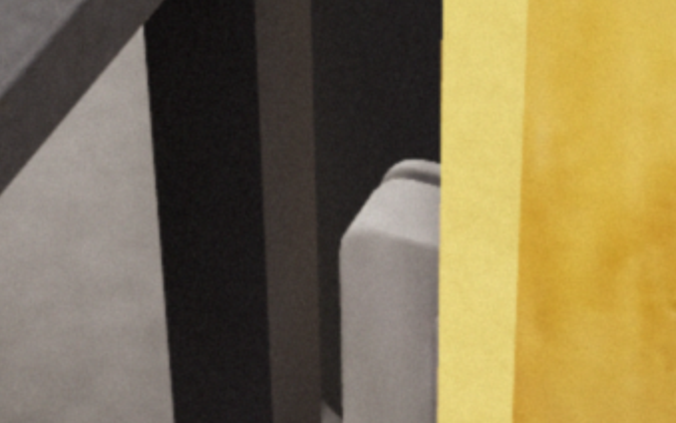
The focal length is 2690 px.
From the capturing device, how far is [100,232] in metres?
1.364

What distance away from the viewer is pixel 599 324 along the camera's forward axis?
0.474 m

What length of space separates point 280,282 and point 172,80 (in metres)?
0.090

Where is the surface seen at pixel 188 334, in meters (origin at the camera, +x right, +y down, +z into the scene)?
(-0.052, 0.043, 0.938)

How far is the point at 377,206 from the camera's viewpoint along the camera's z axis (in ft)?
1.715

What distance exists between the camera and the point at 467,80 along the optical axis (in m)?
0.453

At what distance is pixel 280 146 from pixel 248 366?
0.092m

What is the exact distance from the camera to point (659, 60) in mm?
433

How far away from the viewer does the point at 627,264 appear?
0.463 m

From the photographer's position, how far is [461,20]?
446 millimetres

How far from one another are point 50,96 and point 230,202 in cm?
23.8

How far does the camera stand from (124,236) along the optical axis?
1361 millimetres

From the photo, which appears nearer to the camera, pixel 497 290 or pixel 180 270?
pixel 497 290

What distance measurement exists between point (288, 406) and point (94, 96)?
51.9 cm

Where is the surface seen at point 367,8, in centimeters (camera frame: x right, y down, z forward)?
(1.2, -8.1, 107.4)
